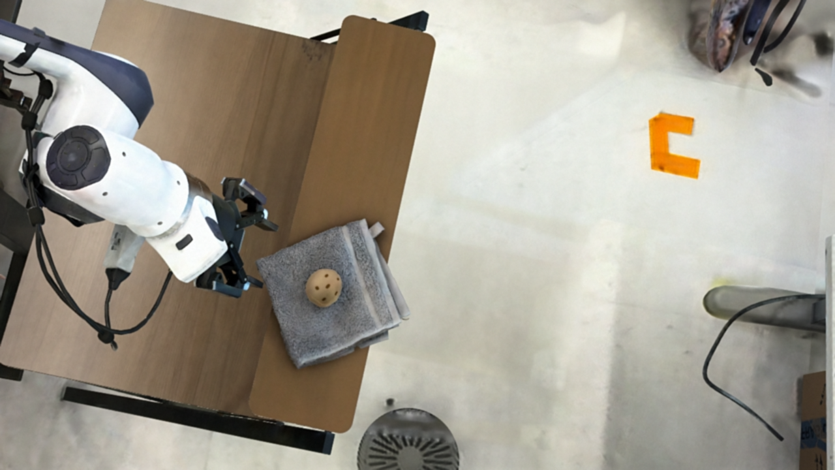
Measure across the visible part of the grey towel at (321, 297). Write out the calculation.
Real size ≈ 18.1 cm
Opposite edges: (275, 314), (391, 272)
Size in the image = √((391 − 275)² + (314 − 272)²) = 123 px
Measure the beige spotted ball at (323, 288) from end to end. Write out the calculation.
Real size ≈ 5.3 cm
Opposite edges: (323, 268), (323, 306)
Size in the image = 306 − 268 = 38 px
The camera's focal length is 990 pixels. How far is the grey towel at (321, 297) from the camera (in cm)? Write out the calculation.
Distance from the camera = focal length × real size ÷ size in the image = 990 × 18.1 ÷ 123 = 145.7 cm
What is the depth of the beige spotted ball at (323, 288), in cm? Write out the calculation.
Distance from the camera = focal length × real size ÷ size in the image = 990 × 5.3 ÷ 38 = 138.1 cm
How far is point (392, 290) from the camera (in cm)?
145.3
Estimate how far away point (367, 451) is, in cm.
221.9
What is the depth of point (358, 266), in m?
1.44
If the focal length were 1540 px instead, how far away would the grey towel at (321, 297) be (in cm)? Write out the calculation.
Distance from the camera = focal length × real size ÷ size in the image = 1540 × 18.1 ÷ 123 = 226.6 cm
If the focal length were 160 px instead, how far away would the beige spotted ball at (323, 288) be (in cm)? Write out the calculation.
Distance from the camera = focal length × real size ÷ size in the image = 160 × 5.3 ÷ 38 = 22.3 cm
